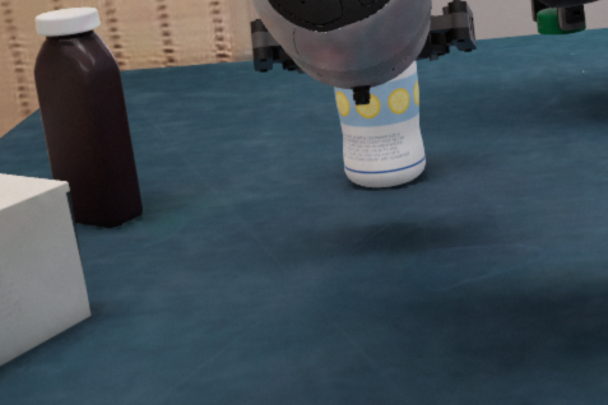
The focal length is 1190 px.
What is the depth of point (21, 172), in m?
1.055
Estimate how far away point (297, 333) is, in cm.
68.5
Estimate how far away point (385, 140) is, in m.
0.911
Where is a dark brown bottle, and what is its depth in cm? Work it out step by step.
Location: (97, 167)
Opposite edges: (70, 34), (102, 227)
Apparent size = sqrt((102 - 70)**2 + (227 - 34)**2) = 196 px
Actual size ~ 14.6 cm
Distance from the camera = focal length * actual size / apparent size = 1190 * 14.6 / 196 = 88.6 cm
